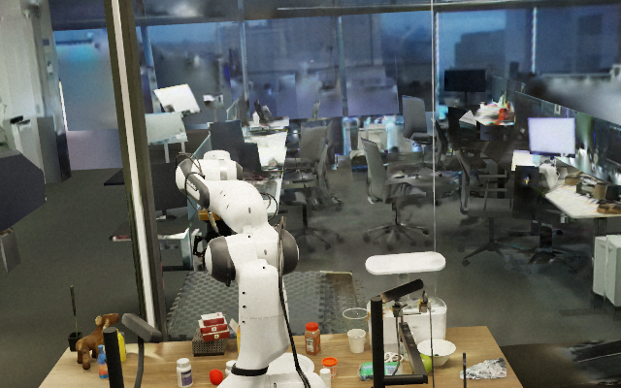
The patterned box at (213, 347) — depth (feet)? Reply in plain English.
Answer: The photo places the patterned box at (213, 347) at a depth of 8.0 feet.
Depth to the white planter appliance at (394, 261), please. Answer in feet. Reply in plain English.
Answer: The white planter appliance at (394, 261) has a depth from the camera of 7.8 feet.
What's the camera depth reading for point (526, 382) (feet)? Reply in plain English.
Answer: The depth at point (526, 382) is 7.8 feet.
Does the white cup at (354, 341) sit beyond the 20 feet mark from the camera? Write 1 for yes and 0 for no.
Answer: 0
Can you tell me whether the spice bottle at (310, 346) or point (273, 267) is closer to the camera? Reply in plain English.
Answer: Of the two, the spice bottle at (310, 346) and point (273, 267), the one nearest the camera is point (273, 267).
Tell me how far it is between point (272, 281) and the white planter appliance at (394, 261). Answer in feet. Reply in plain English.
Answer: Measured in 3D, the distance from point (272, 281) to the white planter appliance at (394, 261) is 3.0 feet.
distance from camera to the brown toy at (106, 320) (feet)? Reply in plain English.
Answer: The camera sees the brown toy at (106, 320) at a depth of 8.1 feet.
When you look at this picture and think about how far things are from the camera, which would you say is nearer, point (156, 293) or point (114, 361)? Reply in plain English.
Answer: For point (156, 293) versus point (114, 361), closer to the camera is point (114, 361).
